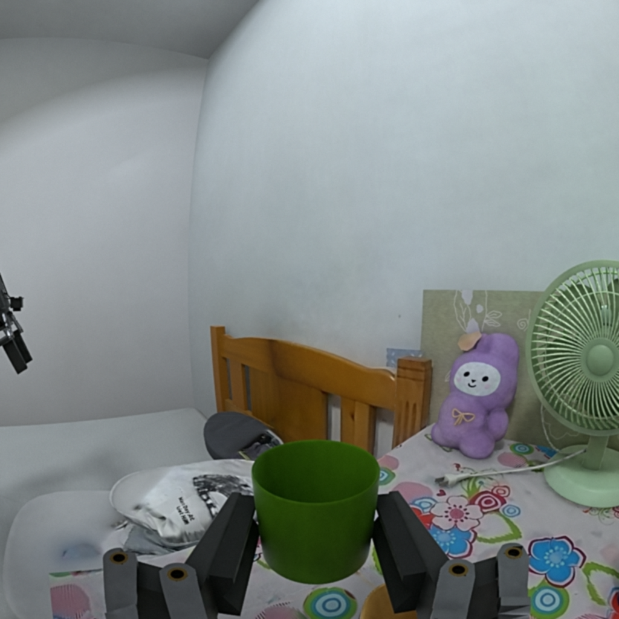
how much farther is the spot at pixel x=497, y=257 compared to the light green desk fan at x=597, y=341
Give it in mm. The spot at pixel x=497, y=257 is 279 mm farther back.
Find the distance between the spot at pixel x=147, y=279 and the camera. Give it in mm. The spot at pixel x=147, y=279 sits about 1660 mm away.
Give the depth of the small green cup at x=317, y=546 relative to the camera. Give it in mm. 90 mm or so.
Check which of the spot at pixel x=390, y=210 and the purple plush rabbit at x=465, y=416 is farther from the camera. I think the spot at pixel x=390, y=210.
How far off is the small green cup at x=317, y=546 from the light green desk fan at x=597, y=341, in mm? I'd say 352 mm.
Report the point-to-point distance between the spot at pixel x=372, y=215 and the purple plush rabbit at x=465, y=416. Give it in mm. Approximately 520 mm.
